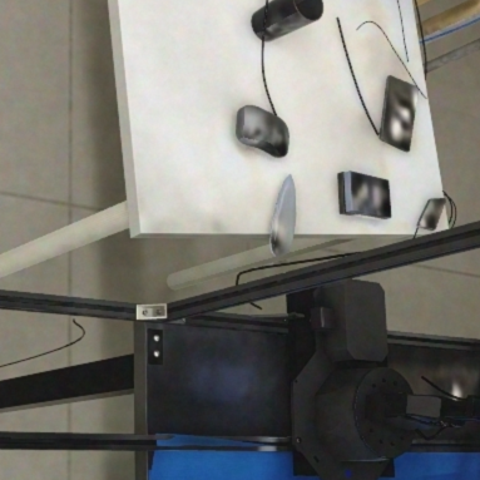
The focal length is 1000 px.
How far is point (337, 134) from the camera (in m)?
1.61
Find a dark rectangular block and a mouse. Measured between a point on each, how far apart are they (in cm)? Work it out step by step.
Dark rectangular block: pixel (372, 189), depth: about 158.6 cm
Mouse: pixel (272, 142), depth: about 148.4 cm
Offset across the image: about 18.8 cm
Depth offset = 158.6 - 148.4 = 10.2 cm
Distance = sqrt(offset across the image^2 + depth offset^2) = sqrt(18.8^2 + 10.2^2) = 21.4 cm
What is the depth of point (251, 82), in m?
1.52
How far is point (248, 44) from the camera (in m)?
1.54
